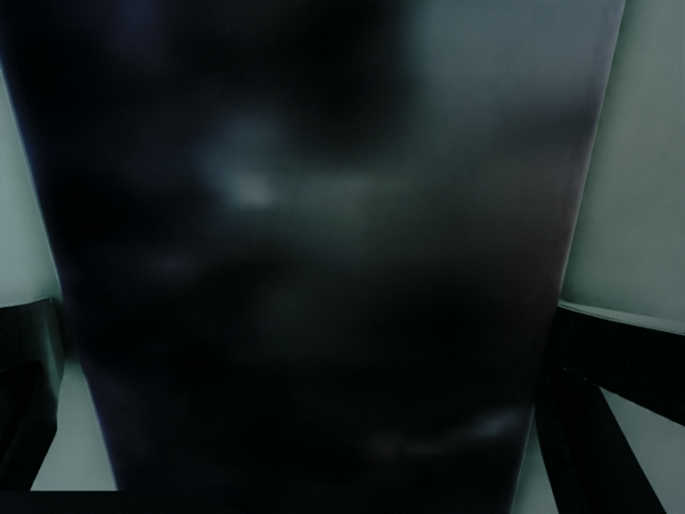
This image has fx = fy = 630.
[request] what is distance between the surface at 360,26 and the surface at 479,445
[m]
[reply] I get 0.072 m.
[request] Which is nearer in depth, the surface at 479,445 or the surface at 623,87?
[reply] The closer one is the surface at 623,87.
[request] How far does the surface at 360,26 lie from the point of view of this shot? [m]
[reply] 0.073 m or so.
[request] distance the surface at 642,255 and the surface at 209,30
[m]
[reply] Just about 0.073 m.
